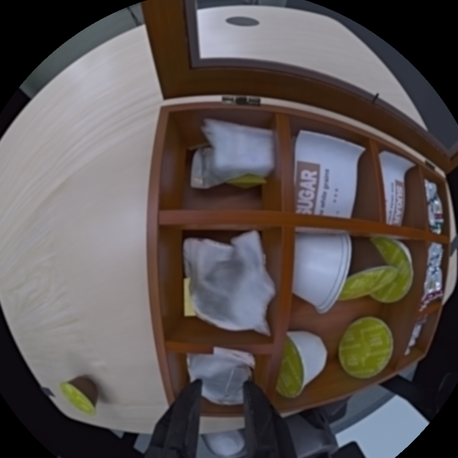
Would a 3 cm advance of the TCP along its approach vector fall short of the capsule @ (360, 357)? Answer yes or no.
no
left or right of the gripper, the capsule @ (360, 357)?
right
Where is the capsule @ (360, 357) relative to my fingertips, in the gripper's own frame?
right: 11.5 cm, down: 1.3 cm, forward: 1.5 cm
